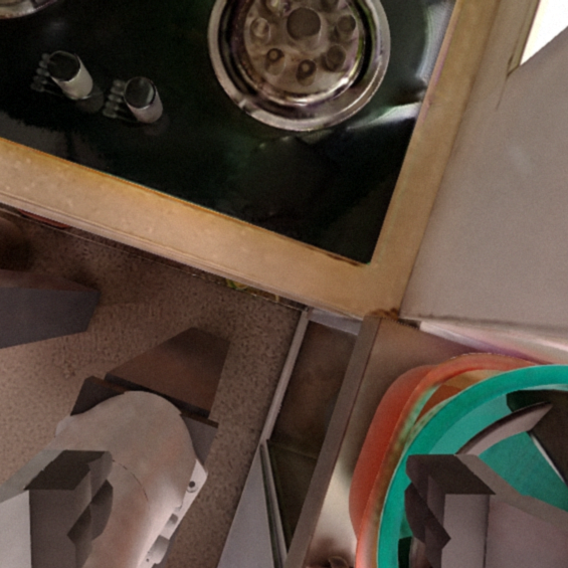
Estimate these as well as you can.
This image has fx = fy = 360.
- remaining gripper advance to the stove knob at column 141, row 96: 34.4 centimeters
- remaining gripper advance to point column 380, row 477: 20.5 centimeters
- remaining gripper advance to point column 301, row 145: 38.3 centimeters
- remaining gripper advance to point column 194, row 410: 35.8 centimeters
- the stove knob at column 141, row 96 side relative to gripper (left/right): left
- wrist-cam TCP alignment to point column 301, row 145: right by 5.5 centimeters / up by 20.0 centimeters
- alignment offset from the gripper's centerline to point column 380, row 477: right by 10.3 centimeters / down by 12.9 centimeters
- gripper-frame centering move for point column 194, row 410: left by 8.1 centimeters / down by 13.6 centimeters
